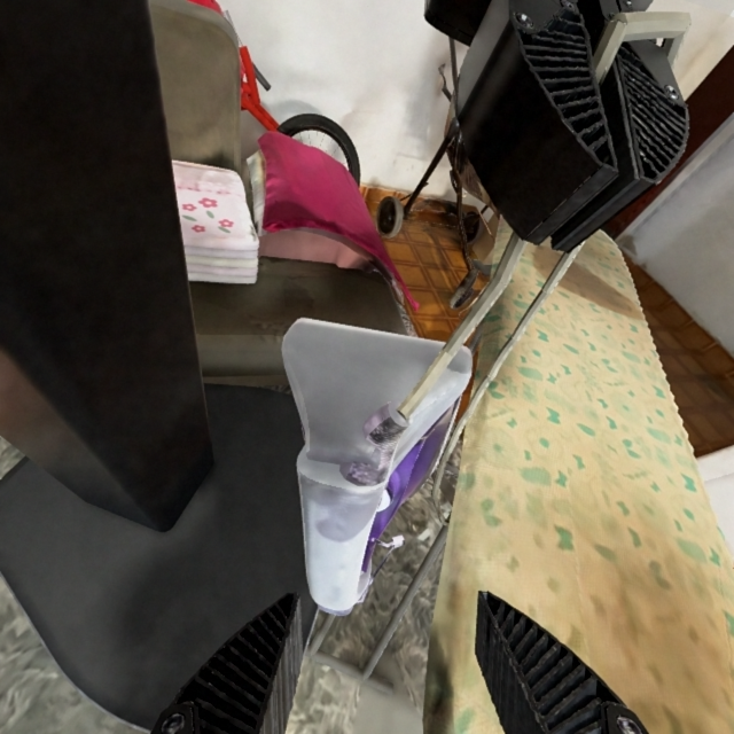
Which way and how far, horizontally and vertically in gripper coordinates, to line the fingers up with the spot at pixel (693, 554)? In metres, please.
Right 0.268 m; down 0.069 m.

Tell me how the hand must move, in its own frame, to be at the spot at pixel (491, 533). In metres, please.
Right 0.081 m; down 0.027 m; forward 0.103 m.

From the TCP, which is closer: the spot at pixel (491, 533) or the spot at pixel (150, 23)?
The spot at pixel (491, 533).

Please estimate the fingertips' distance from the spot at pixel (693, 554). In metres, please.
0.312 m.

